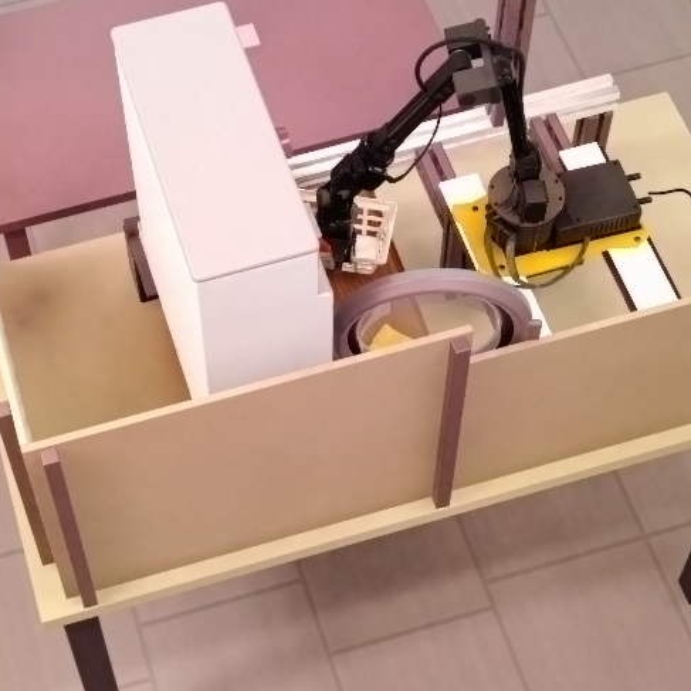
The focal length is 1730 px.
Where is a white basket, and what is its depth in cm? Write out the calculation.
Location: (365, 263)
Edge pixels: (363, 273), (375, 200)
Apparent span = √((375 - 363)² + (273 - 200)²) = 74 px
Real span ≈ 10.3 cm
Distance from the camera = focal length · real span / apparent span = 1730 · 10.3 / 74 = 240.8 cm
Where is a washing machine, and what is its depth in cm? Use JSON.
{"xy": [264, 264], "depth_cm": 185.7}
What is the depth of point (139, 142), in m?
2.07
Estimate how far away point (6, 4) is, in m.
3.90
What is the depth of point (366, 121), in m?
2.73
